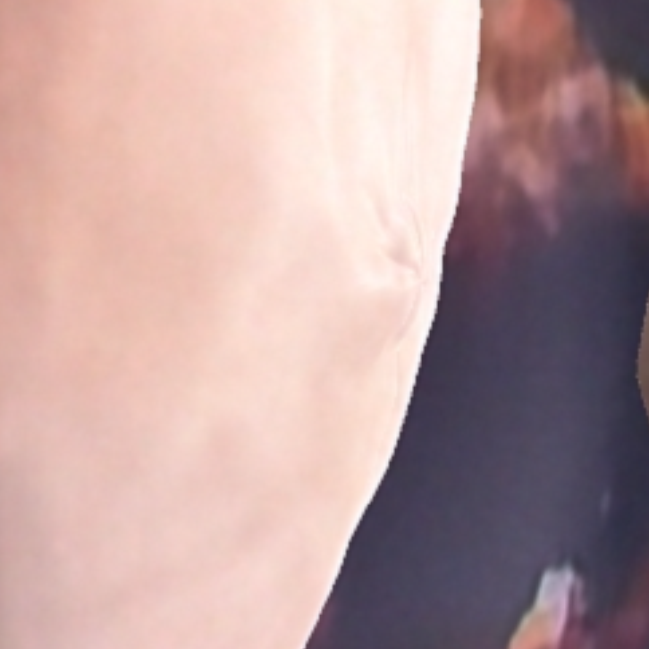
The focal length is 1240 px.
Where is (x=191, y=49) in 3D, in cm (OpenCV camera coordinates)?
(-0.8, -1.7, 7.6)

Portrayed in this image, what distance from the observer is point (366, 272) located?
10.3cm

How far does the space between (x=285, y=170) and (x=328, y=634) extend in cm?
12.2

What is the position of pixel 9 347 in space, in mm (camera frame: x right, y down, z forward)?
(-19, 1, 75)

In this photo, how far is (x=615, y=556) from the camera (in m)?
0.250

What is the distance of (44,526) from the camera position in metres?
0.082

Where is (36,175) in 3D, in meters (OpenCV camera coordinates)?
(-0.017, -0.009, 0.073)

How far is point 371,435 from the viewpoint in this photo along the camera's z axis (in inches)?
4.53

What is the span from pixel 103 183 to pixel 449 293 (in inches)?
4.54

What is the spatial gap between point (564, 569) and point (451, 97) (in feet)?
0.452

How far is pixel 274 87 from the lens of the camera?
83mm

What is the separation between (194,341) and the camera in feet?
0.273

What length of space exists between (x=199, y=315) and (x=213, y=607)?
0.089 feet

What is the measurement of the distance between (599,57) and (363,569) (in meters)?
0.086

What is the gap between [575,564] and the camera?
24.0 cm

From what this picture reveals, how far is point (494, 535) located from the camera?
8.54 inches

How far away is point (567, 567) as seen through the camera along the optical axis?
0.238 metres
